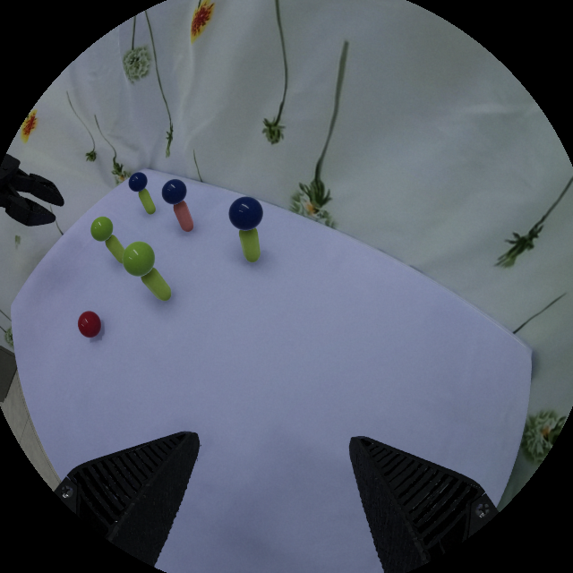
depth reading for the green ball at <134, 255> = 158 mm.
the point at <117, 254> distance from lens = 240 mm.
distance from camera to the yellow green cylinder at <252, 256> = 243 mm.
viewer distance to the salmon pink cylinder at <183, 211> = 258 mm.
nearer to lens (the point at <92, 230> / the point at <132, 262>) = The point at <132, 262>.
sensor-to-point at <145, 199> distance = 292 mm.
